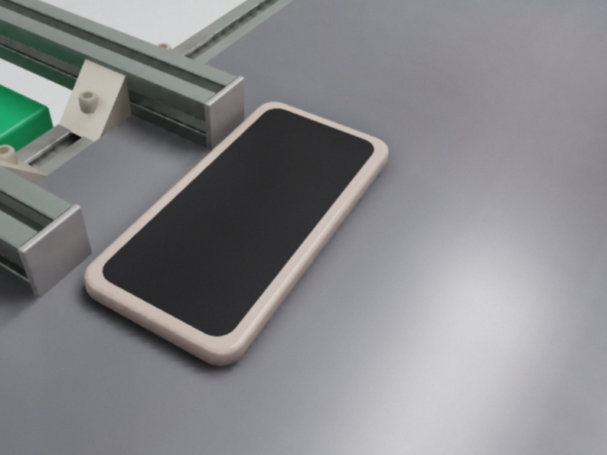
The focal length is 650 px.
(1) Of the surface at (x=511, y=247) and the surface at (x=585, y=151), which has the smaller depth?
Solution: the surface at (x=511, y=247)
(2) How far is the phone at (x=185, y=290) from me, looking through this camera? A rough figure will do.
Solution: 25 cm
(3) Roughly how much farther back than the surface at (x=367, y=283) is the surface at (x=123, y=117)? A rough figure will do.
Solution: 7 cm
(4) Could you check if the surface at (x=471, y=282) is closer to the camera than 60 cm?
Solution: yes
(5) Report the depth value at the surface at (x=318, y=64). A rough figure will do.
Solution: 39 cm
(6) Guess how far the surface at (x=203, y=94) is from the lens. A rough figure will do.
Solution: 31 cm
(7) what's the real distance the phone at (x=185, y=290) to the surface at (x=585, y=151)
A rough figure will do.
Solution: 22 cm
